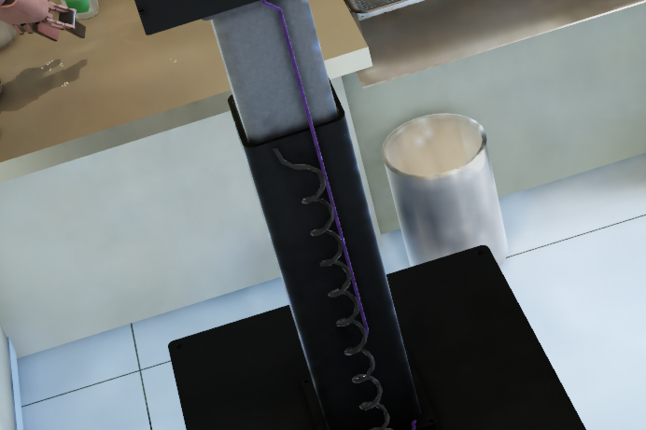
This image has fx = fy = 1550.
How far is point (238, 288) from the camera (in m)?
3.196
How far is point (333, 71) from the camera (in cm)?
239.6
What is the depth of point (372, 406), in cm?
221.6
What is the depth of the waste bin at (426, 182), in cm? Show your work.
Real size ≈ 19.5 cm
Edge pixels: (394, 204), (495, 184)
Size in pixels = sqrt((495 - 394)^2 + (204 - 184)^2) = 103 px
Distance = focal length * real size / size in pixels = 1550 * 19.5 / 103 = 293.4 cm
